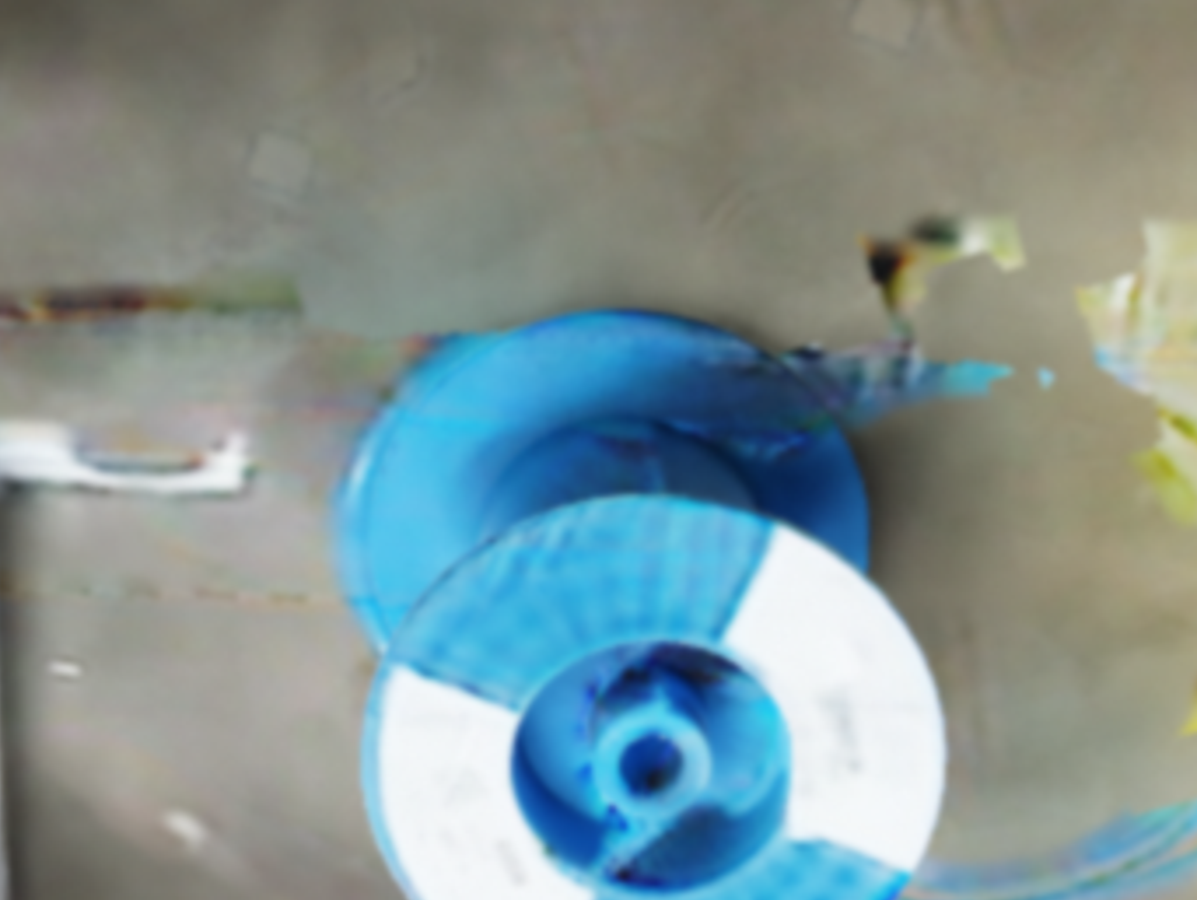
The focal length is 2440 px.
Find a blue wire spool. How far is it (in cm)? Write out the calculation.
Location: (659, 520)
Opposite edges: (382, 660), (923, 660)
Size in pixels = 923 - 382 = 541 px
True size: about 20.7 cm
Depth = focal length * true size / size in pixels = 2440 * 20.7 / 541 = 93.4 cm
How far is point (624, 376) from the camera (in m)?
1.155
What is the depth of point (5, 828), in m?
1.242
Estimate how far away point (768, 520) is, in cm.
91.8
